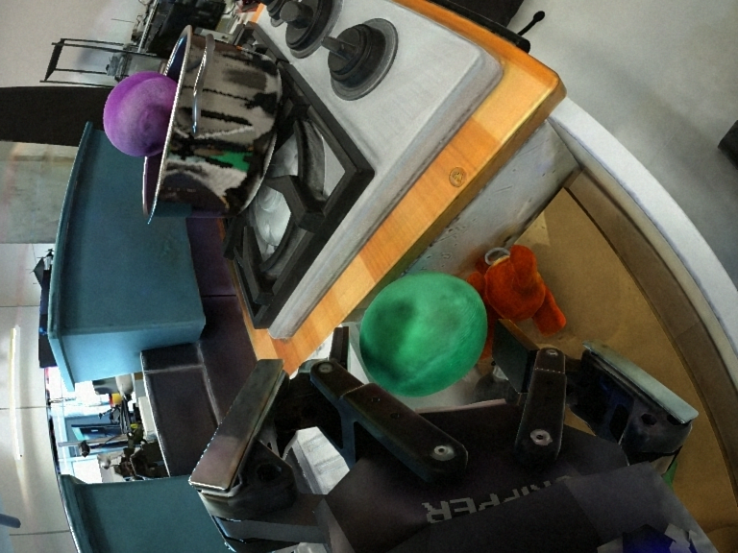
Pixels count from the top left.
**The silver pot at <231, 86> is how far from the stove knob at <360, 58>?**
~0.068 meters.

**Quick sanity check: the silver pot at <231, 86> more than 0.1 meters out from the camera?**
Yes.

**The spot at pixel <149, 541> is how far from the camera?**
~0.110 meters.

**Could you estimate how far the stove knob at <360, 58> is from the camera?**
~0.139 meters.

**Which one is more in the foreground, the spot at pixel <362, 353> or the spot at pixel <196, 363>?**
The spot at pixel <362, 353>.

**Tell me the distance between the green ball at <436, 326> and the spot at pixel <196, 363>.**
~0.197 meters.

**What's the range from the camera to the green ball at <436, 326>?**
~0.134 meters.

